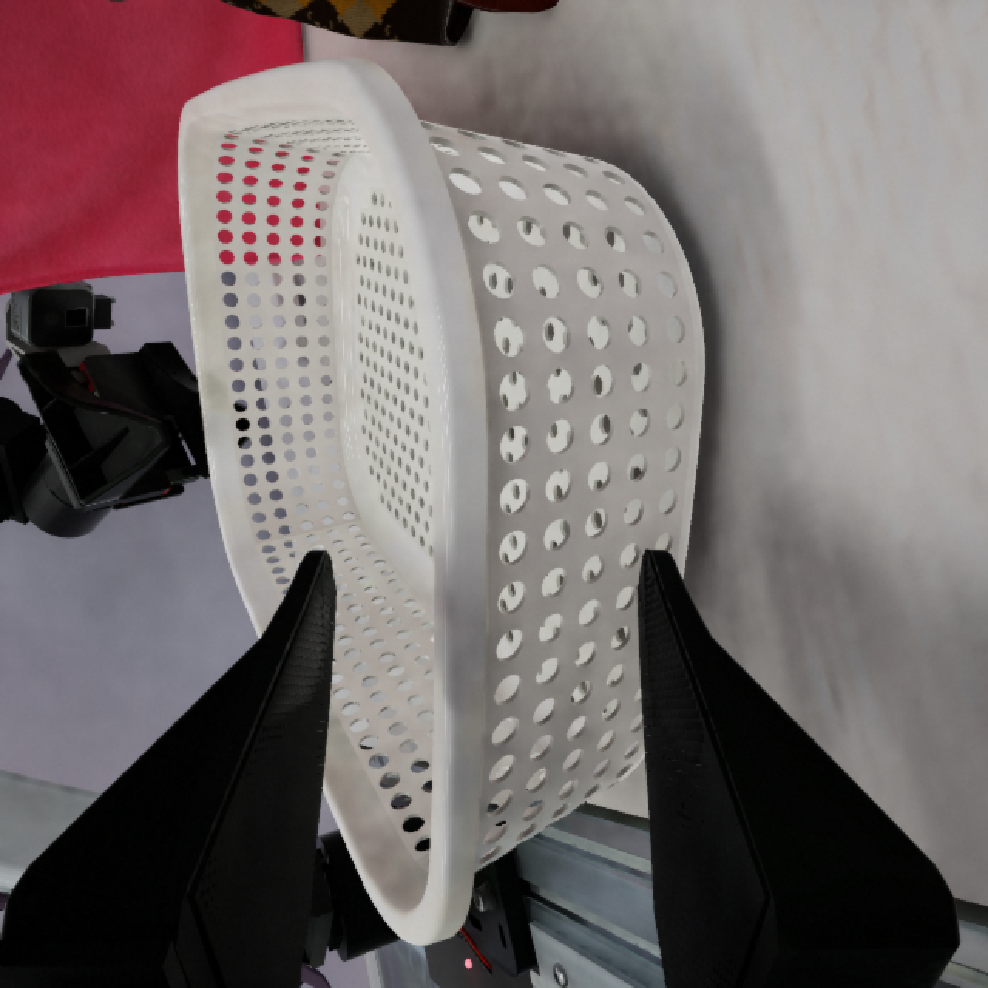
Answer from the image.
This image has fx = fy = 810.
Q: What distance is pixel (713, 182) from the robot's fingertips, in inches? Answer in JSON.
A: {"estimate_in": 4.7}
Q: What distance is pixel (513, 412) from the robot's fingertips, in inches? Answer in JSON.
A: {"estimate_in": 1.6}
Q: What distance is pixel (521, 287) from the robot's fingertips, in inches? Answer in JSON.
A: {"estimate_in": 2.6}
